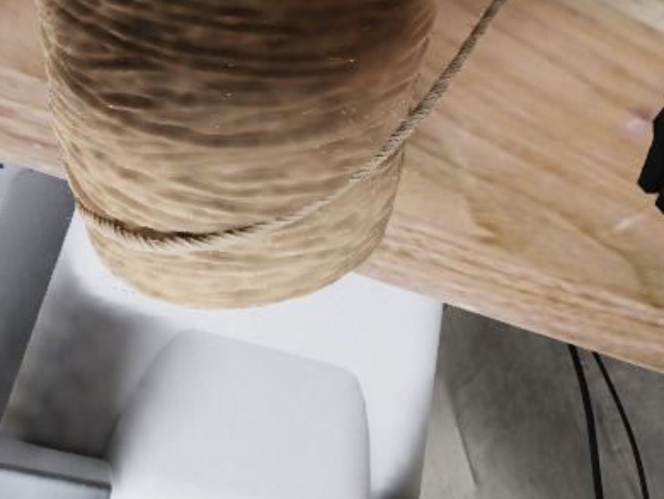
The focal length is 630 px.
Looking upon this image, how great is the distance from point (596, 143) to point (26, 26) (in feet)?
0.510

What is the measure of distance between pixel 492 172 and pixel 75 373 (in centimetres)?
33.3

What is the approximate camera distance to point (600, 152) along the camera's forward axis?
0.184 meters

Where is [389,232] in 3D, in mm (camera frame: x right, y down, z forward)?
(17, -6, 200)

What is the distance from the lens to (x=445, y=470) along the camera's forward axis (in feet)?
4.795

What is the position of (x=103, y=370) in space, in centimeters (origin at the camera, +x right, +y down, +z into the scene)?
(-15.3, 7.8, 42.4)

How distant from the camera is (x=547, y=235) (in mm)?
207

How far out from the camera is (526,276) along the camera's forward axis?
0.720 feet

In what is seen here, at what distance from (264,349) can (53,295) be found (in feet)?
0.508

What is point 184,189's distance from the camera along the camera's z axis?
0.317ft

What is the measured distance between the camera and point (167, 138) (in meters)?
0.089

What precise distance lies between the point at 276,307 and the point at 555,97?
0.336 m

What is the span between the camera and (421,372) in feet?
1.718

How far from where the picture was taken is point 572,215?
0.201 m

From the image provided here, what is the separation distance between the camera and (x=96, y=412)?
1.377 feet

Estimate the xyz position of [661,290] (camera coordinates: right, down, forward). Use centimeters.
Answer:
(11.0, 1.2, 22.9)
